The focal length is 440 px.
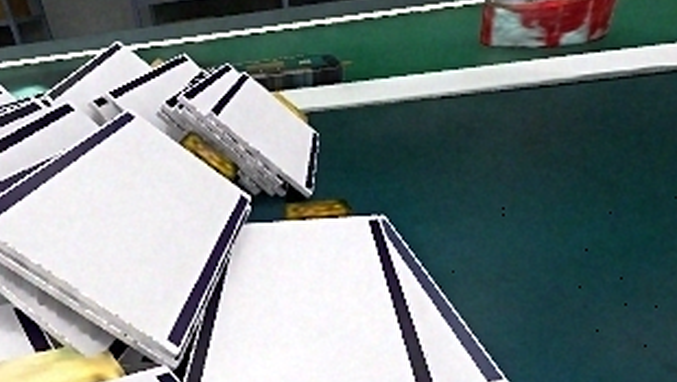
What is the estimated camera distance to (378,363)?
0.081 m

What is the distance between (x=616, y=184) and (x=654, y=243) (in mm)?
35

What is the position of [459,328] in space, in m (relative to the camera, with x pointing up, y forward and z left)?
(-0.028, 0.093, -0.022)

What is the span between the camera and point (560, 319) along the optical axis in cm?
10.1

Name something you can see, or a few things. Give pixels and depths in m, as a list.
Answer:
- white rectangular panel (129, 193): 0.096 m

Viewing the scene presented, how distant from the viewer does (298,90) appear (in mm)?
291

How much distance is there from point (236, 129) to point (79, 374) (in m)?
0.094

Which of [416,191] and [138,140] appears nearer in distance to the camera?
[138,140]

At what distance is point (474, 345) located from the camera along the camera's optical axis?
0.089 metres

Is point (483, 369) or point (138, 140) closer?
point (483, 369)

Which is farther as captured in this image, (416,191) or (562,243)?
(416,191)

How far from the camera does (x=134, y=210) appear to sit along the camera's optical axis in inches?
3.66

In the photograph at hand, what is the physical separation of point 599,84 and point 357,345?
233mm

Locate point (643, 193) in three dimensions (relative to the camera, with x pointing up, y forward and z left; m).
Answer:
(-0.002, 0.152, -0.085)

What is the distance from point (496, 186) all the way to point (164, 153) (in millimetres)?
107

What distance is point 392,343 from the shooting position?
0.086 meters

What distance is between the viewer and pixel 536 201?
0.148 m

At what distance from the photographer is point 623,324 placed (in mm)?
100
